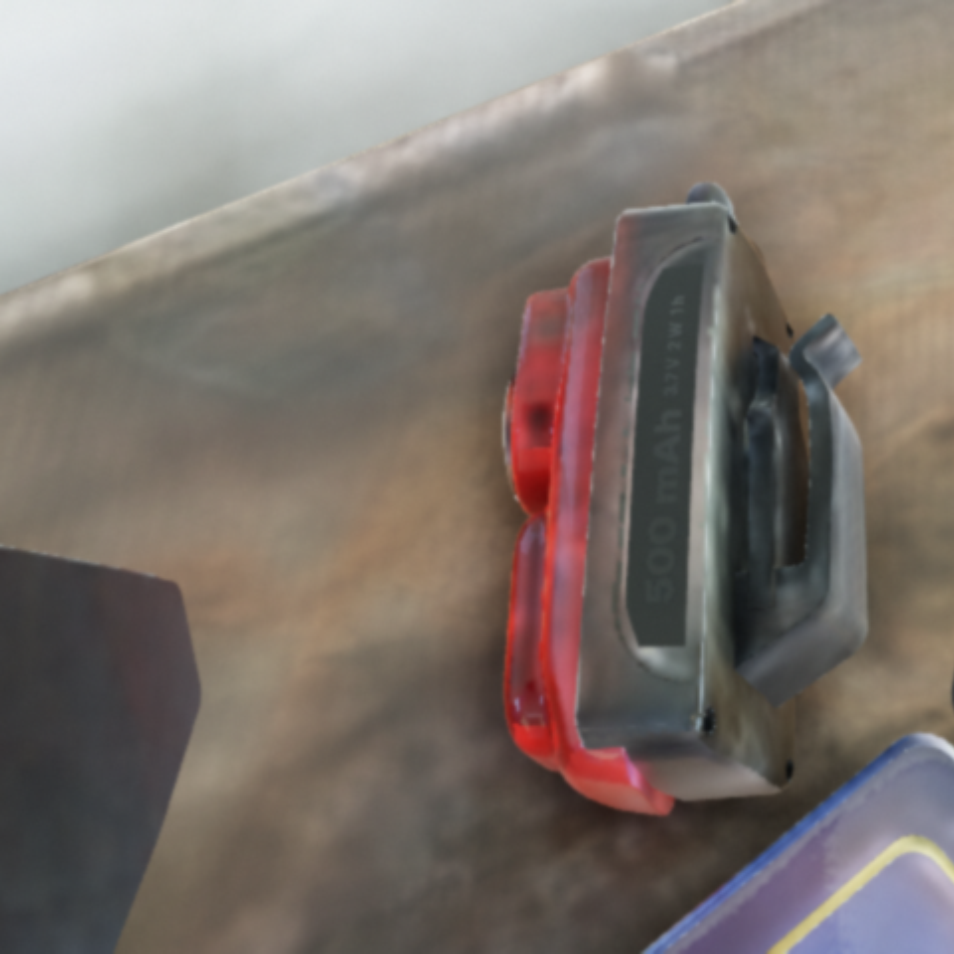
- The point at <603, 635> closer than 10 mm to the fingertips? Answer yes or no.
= No.
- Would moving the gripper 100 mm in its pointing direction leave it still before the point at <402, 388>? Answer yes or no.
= No.
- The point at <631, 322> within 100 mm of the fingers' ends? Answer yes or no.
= Yes.
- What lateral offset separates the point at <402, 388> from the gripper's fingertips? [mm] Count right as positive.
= -22
